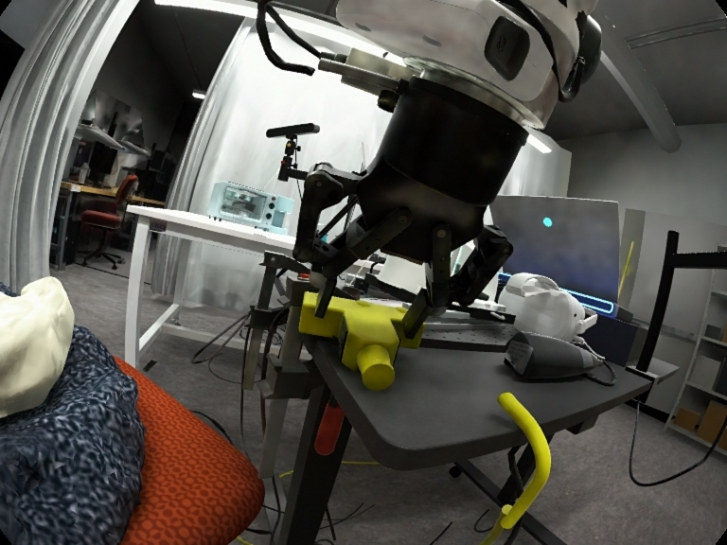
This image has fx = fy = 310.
Camera-to-toaster oven at column 281, row 205 range, in cm? Number only.
Answer: 158.6
Let me know the depth of the dark grey clamp at column 283, row 380. Report lengths in cm. Number only.
Answer: 27.7
I'd like the distance from the camera to the surface at column 434, row 347. Report lengths in cm. Number only.
Answer: 33.0
Estimate the distance from the camera to the surface at column 310, row 240. Report lengths in cm. Number only.
Answer: 17.9
Looking at this photo, is the surface at column 279, row 219 farther from the camera than the surface at column 396, row 1? Yes or no?
Answer: yes
Tell me the distance from the viewpoint to the surface at column 479, row 12. Report lengths in cm. Number only.
Answer: 6.1
What distance separates the surface at column 381, row 301 from the camera, in cm? Number only.
Answer: 44.9
how far away is the surface at column 259, row 197 from the camera in this shot
Report lengths in cm. Number only.
Answer: 157.4
